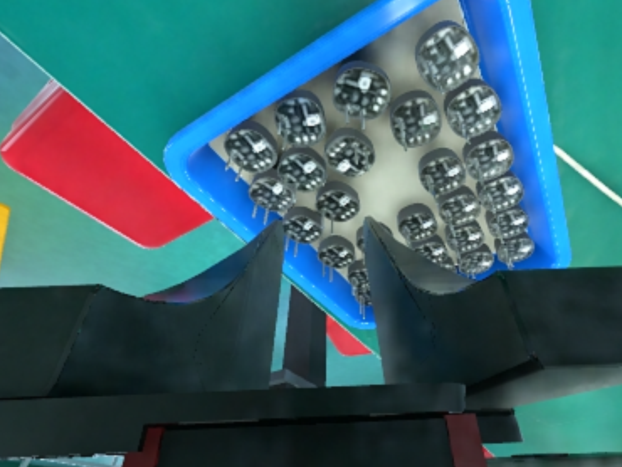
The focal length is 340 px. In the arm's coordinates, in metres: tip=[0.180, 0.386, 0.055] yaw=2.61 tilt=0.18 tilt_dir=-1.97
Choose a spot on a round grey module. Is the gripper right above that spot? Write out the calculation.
Round grey module: pixel (332, 207)
Where the gripper would land: (324, 151)
Offset right in the picture ≈ 0.003 m
Offset up in the picture ≈ -0.041 m
Picture right, in the arm's axes = (cos(yaw), sin(yaw)) = (cos(2.61), sin(2.61)) = (-0.862, 0.507)
Picture up, in the arm's axes = (-sin(yaw), cos(yaw)) = (-0.507, -0.862)
Move = offset right × picture right + offset up × picture up = 0.003 × (-0.862, 0.507) + (-0.041) × (-0.507, -0.862) = (0.018, 0.037) m
New position = tip + move = (0.180, 0.386) + (0.018, 0.037) = (0.198, 0.423) m
Length of the move = √(0.018² + 0.037²) = 0.041 m
Lined up (within 0.02 m)? 0.041 ≥ 0.02, so no
